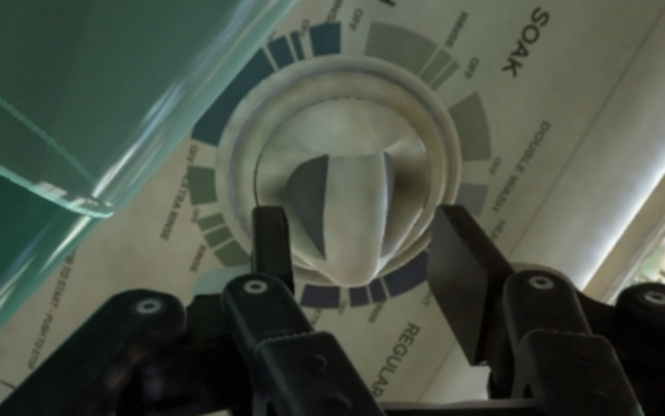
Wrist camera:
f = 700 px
Operator: Say how far the surface at (147,230) is from the washer timer knob @ (357,127). A rough figure will do.
Robot: around 3 inches
Operator: Of the surface at (259,366) and the washer timer knob @ (357,127), which lies nearer to the camera?
Robot: the surface at (259,366)
Operator: How far does the surface at (147,230) lie from the point of view of this shot? A rough figure will do.
Robot: around 9 inches
Operator: Is the surface at (386,275) nearer to the camera than the surface at (606,332), or the other way round?
Robot: the surface at (606,332)
Operator: between the surface at (420,268) and the surface at (210,289) which is further from camera
Robot: the surface at (420,268)
